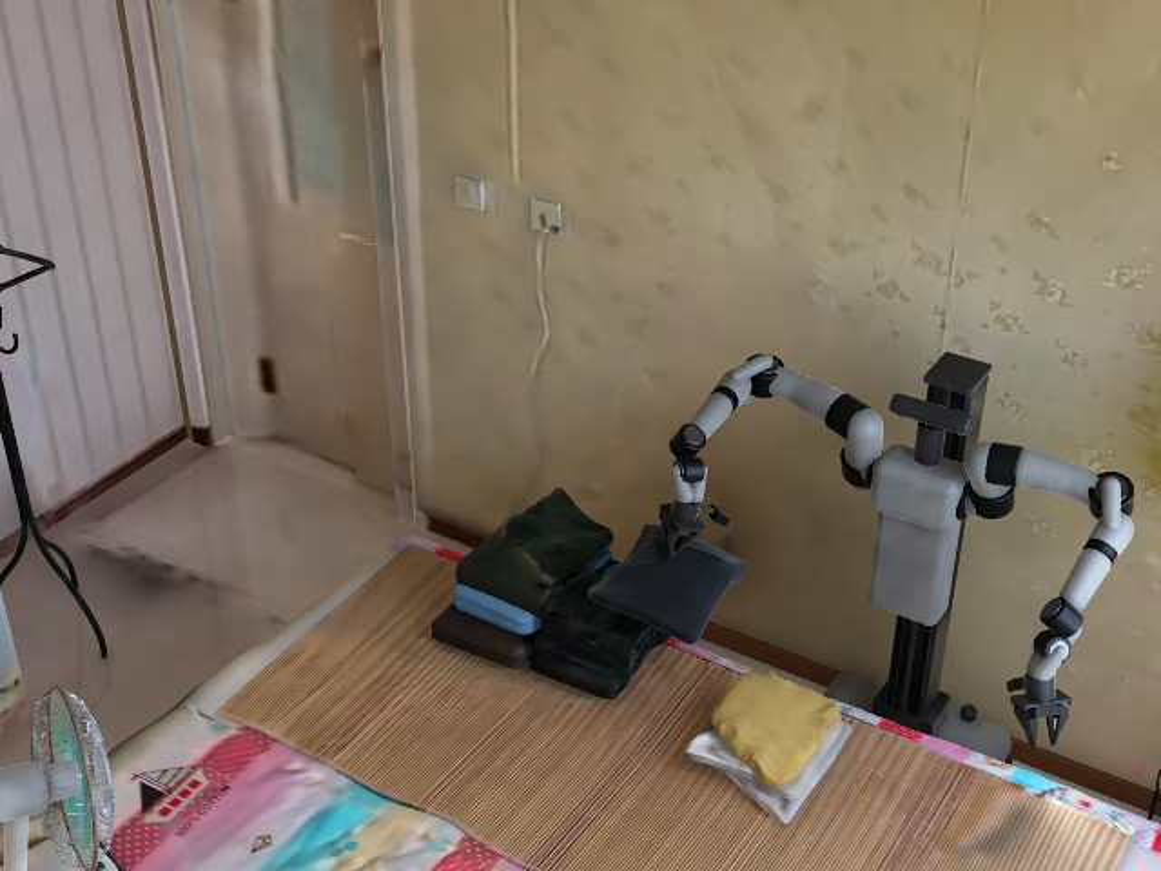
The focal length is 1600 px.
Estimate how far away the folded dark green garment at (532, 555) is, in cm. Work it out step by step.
Actual size ~ 20.6 cm
Endpoints: (500, 525), (564, 585)
Size in the image = sqrt((564 - 500)**2 + (585 - 525)**2) = 88 px
Distance = focal length * actual size / size in the image = 1600 * 20.6 / 88 = 374.5 cm
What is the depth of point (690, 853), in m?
3.195
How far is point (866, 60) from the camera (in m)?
3.496
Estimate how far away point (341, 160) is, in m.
4.619
